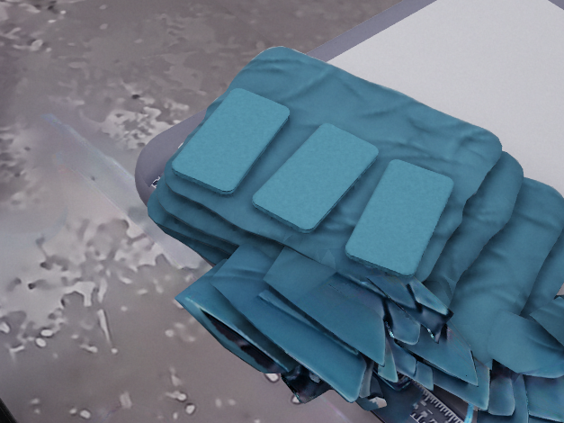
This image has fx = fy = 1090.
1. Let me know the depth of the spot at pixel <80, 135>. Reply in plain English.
As far as I can tell, the spot at pixel <80, 135> is 2.10 meters from the camera.
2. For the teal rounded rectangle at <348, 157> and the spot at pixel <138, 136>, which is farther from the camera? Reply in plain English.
Looking at the teal rounded rectangle at <348, 157> and the spot at pixel <138, 136>, the one further back is the spot at pixel <138, 136>.
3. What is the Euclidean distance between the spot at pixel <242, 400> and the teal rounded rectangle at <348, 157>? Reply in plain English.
From the spot at pixel <242, 400> to the teal rounded rectangle at <348, 157> it is 0.88 meters.
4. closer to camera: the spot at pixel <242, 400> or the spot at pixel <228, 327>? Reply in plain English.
Of the spot at pixel <242, 400> and the spot at pixel <228, 327>, the lower depth value goes to the spot at pixel <228, 327>.
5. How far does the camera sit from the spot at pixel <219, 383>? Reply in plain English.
From the viewpoint of this photo, the spot at pixel <219, 383> is 1.75 meters away.
